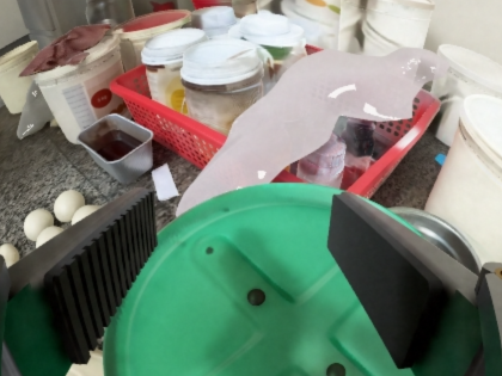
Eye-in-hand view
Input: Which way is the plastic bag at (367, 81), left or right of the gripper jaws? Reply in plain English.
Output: Hmm, right.
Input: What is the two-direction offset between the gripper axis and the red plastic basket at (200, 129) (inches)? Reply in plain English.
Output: Move 2 inches left and 1 inch up.
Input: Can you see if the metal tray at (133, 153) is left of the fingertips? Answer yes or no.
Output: Yes.
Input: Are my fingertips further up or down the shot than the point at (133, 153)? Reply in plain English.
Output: The fingertips are further down in the shot.
